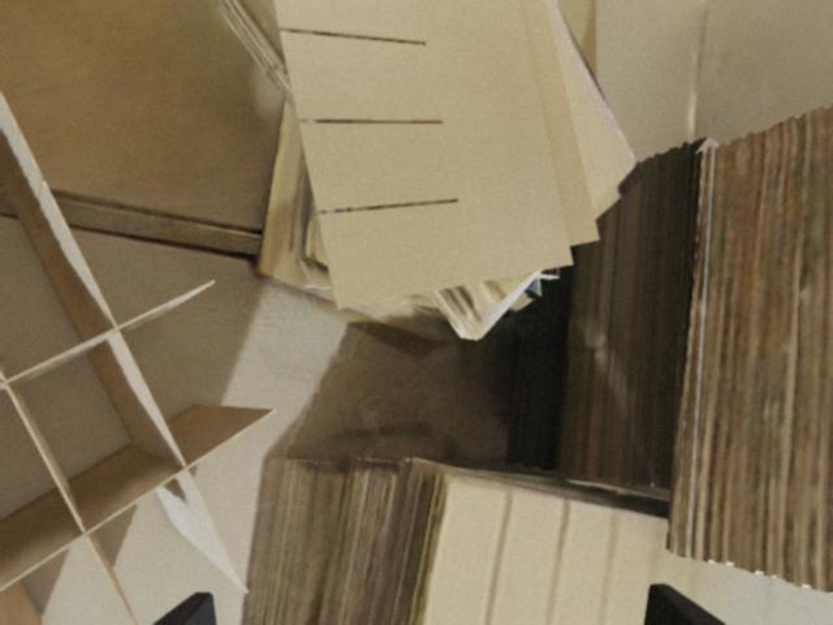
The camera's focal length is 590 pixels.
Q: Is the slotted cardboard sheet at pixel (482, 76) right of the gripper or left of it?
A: Right
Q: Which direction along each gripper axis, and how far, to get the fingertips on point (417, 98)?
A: Left by 0.5 centimetres, up by 9.9 centimetres, forward by 31.9 centimetres
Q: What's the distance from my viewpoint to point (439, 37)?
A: Approximately 39.5 centimetres
